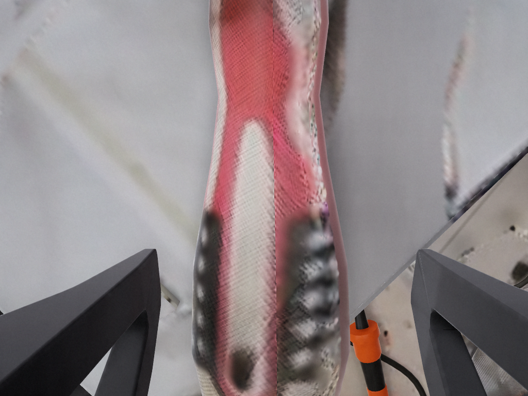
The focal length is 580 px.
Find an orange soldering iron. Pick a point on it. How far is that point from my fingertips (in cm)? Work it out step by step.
Where the fingertips would meet: at (286, 273), depth ≈ 13.1 cm
Orange soldering iron: at (362, 347), depth ≈ 60.3 cm
Ahead = object depth − fingertip depth = 60.3 − 13.1 = 47.2 cm
Right of the fingertips ≈ 9.7 cm
Down from the fingertips ≈ 13.7 cm
Straight-line distance = √(ahead² + right² + down²) = √(47.2² + 9.7² + 13.7²) = 50.1 cm
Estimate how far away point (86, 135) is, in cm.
16.0
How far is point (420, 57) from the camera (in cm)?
15.1
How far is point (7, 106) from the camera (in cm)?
15.9
